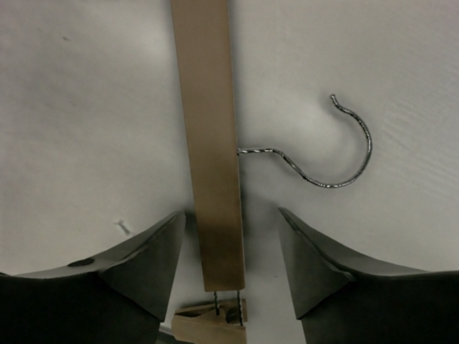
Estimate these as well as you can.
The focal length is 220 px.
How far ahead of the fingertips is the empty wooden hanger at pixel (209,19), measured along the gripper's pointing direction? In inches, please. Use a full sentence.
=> To be level with the empty wooden hanger at pixel (209,19), the gripper must still advance 1.9 inches.
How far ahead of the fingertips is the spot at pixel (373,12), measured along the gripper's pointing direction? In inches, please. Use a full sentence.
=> To be level with the spot at pixel (373,12), the gripper must still advance 2.8 inches.
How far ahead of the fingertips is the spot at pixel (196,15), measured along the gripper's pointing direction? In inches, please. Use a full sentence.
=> To be level with the spot at pixel (196,15), the gripper must still advance 2.0 inches.
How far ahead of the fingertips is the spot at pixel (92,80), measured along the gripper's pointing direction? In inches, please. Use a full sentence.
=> To be level with the spot at pixel (92,80), the gripper must still advance 1.9 inches.
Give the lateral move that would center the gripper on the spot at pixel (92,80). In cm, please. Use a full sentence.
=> The arm's lateral step to align the jaws with the spot at pixel (92,80) is 8.2 centimeters to the left.
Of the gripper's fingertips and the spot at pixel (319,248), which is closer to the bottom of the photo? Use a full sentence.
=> The spot at pixel (319,248) is closer to the bottom edge than the gripper's fingertips.
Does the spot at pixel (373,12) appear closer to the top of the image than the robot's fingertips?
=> Yes.
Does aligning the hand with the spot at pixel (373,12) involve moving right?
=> yes
